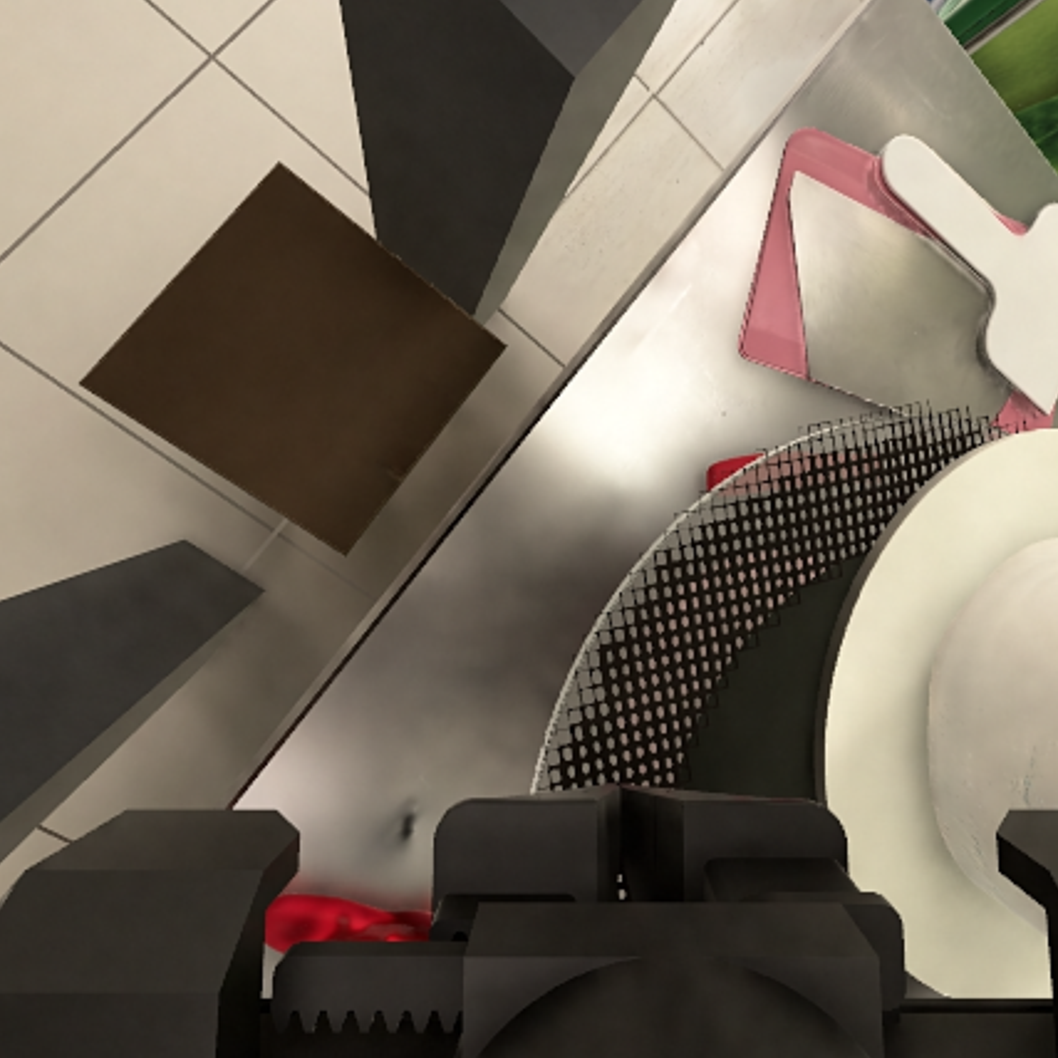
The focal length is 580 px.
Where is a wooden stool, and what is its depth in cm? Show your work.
Location: (313, 353)
Opposite edges: (212, 470), (383, 247)
Size in pixels = sqrt((383 - 212)^2 + (470 - 247)^2) = 281 px
True size: about 25.6 cm
Depth = focal length * true size / size in pixels = 580 * 25.6 / 281 = 52.8 cm
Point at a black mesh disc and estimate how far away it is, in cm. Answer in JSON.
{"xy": [771, 695], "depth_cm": 18.5}
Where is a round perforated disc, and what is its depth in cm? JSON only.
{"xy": [645, 561], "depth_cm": 17.5}
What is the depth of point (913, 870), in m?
0.20
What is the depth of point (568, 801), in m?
0.10
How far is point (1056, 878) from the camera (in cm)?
8.0
